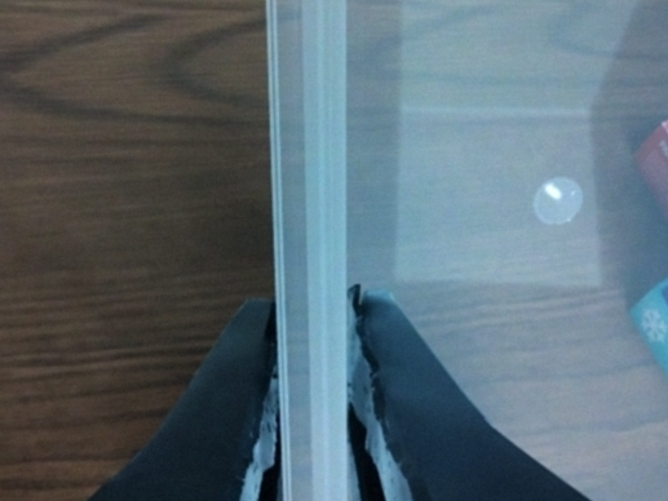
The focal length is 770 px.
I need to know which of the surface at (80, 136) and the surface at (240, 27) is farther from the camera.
the surface at (240, 27)
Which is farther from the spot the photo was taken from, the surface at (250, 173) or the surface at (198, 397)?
the surface at (250, 173)
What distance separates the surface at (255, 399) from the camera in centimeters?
7.0 centimetres
